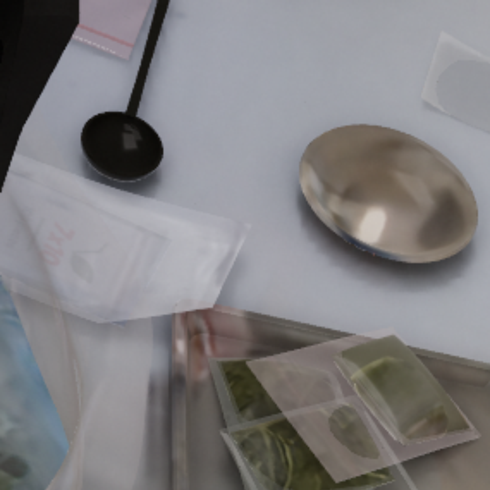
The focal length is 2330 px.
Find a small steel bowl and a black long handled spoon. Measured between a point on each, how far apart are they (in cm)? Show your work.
Small steel bowl: pixel (367, 195), depth ≈ 113.0 cm
Black long handled spoon: pixel (119, 153), depth ≈ 108.8 cm
Offset in the image plane ≈ 11.6 cm
Depth offset = 113.0 - 108.8 = 4.2 cm
Distance = sqrt(offset in the image plane^2 + depth offset^2) = sqrt(11.6^2 + 4.2^2) = 12.3 cm
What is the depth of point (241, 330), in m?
1.033
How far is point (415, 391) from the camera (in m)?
1.026
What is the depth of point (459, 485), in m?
1.026
